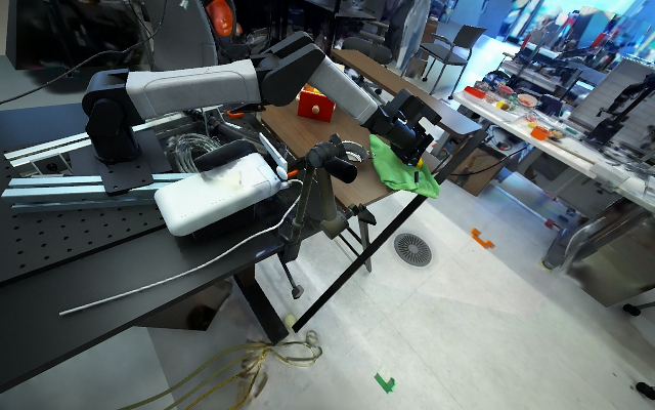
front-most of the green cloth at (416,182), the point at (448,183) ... green cloth at (416,182)
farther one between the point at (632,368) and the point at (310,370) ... point at (632,368)
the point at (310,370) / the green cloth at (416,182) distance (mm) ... 819
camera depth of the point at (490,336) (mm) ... 1274
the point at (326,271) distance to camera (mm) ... 1324
